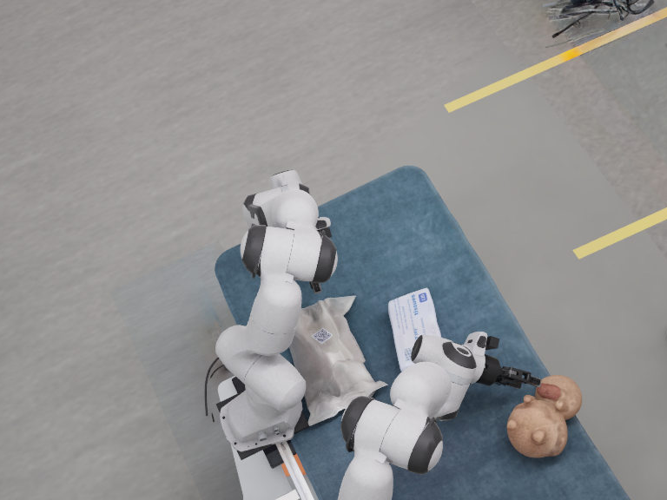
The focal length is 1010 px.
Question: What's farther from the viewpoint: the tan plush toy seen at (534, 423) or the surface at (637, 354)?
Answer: the surface at (637, 354)

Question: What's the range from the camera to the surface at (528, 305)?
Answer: approx. 11.9 feet

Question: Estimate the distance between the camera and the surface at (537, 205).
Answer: approx. 12.5 feet

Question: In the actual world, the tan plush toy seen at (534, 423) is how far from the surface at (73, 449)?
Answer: approx. 5.6 feet

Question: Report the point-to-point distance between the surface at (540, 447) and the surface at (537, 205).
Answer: approx. 4.7 feet

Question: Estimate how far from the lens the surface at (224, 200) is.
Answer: approx. 12.8 feet

